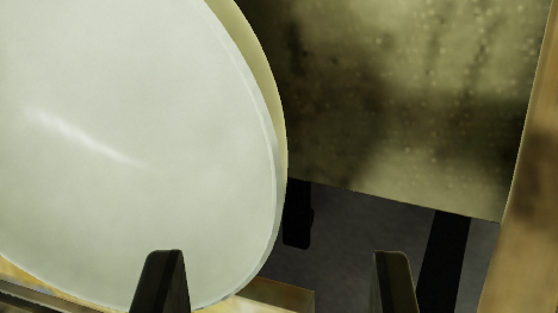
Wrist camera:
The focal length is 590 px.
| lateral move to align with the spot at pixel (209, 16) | 0.6 in to the left |
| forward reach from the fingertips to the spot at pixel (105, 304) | 2.1 in |
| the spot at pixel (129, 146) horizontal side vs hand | left |
